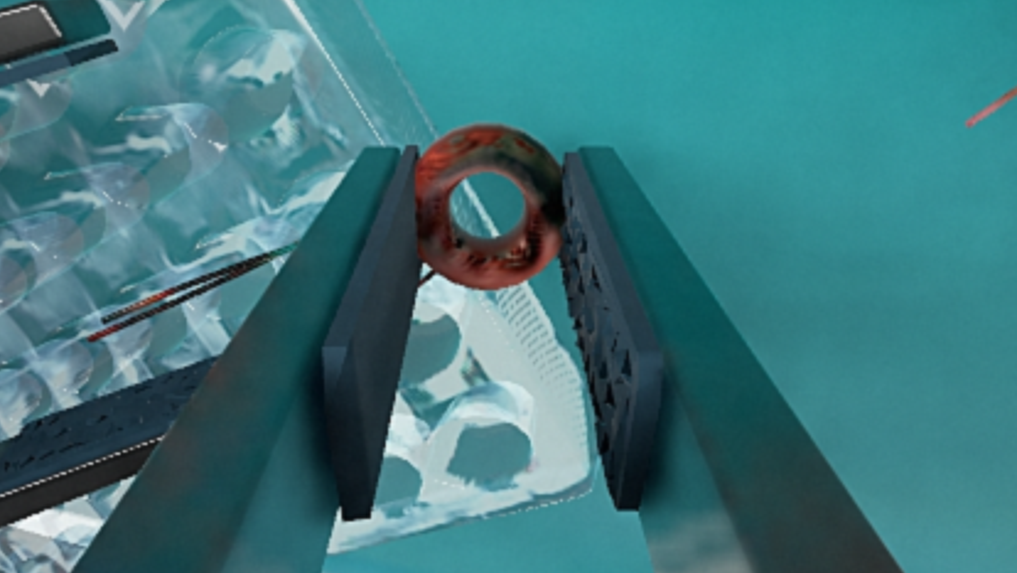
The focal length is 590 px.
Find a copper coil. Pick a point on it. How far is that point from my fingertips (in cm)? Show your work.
Where the fingertips would meet: pixel (488, 202), depth ~ 9.7 cm
Copper coil: pixel (480, 143), depth ~ 8.6 cm
Forward = object depth - fingertip depth = 8.6 - 9.7 = -1.1 cm
Right of the fingertips ~ -0.1 cm
Down from the fingertips ~ -0.8 cm
Distance = sqrt(forward**2 + right**2 + down**2) = sqrt((-1.1)**2 + (-0.1)**2 + (-0.8)**2) = 1.4 cm
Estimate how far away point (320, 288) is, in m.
0.055
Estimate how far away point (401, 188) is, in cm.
7.7
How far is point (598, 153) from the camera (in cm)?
9.0
